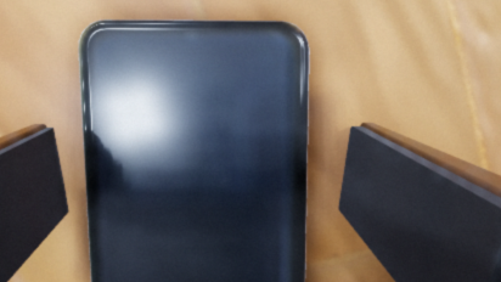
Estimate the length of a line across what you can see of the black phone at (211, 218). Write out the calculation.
True size ≈ 8.0 cm
Edges: (87, 218), (306, 218)
Size in the image = 306 - 87 = 219 px
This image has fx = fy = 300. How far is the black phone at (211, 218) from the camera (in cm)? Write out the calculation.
Depth = focal length × true size / size in the image = 300 × 8.0 / 219 = 11.0 cm
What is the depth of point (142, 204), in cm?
11.0
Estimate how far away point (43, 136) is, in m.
0.083
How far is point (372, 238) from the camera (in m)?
0.078
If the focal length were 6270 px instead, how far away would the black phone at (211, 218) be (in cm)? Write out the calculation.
Depth = focal length × true size / size in the image = 6270 × 8.0 / 219 = 229.0 cm
